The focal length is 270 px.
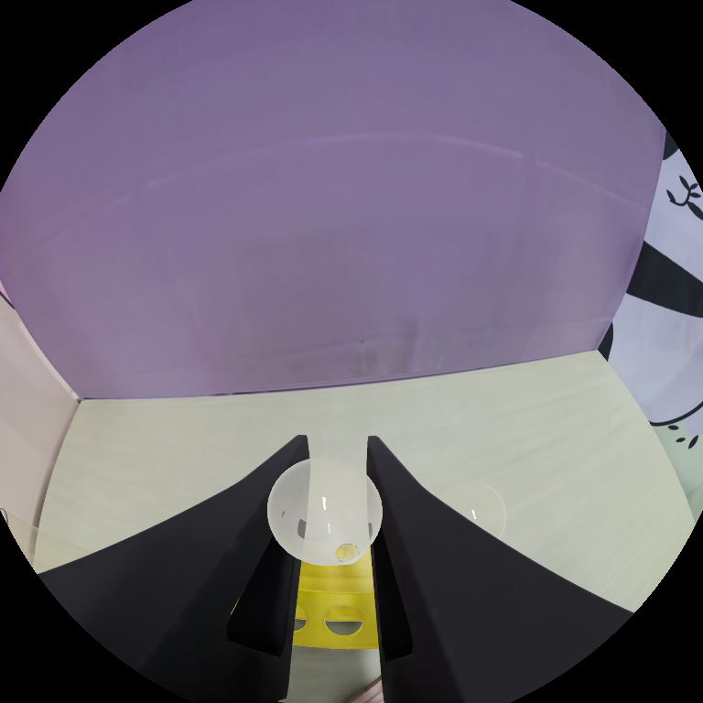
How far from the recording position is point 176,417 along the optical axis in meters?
0.300

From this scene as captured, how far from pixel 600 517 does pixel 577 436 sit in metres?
0.123

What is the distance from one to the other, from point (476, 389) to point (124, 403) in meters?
0.534

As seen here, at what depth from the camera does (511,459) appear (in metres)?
0.255

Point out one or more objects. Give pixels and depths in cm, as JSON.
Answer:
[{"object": "clear empty test tube", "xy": [339, 502], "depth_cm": 3.2}]

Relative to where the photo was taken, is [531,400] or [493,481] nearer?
[493,481]

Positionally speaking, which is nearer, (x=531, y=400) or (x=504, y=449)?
(x=504, y=449)

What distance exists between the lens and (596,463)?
226mm

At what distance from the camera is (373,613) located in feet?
0.324

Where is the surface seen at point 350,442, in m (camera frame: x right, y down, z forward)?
(-0.002, 0.101, 0.284)

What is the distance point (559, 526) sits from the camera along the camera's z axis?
0.599 ft

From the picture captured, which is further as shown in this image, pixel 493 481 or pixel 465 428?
pixel 465 428

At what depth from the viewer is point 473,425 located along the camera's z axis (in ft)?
0.963

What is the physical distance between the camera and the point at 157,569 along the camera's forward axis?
0.054ft

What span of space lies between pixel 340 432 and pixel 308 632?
0.217m

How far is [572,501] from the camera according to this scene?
0.200 meters

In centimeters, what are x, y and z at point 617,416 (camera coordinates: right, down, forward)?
(43.9, 10.6, 27.1)

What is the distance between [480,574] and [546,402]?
1.305 ft
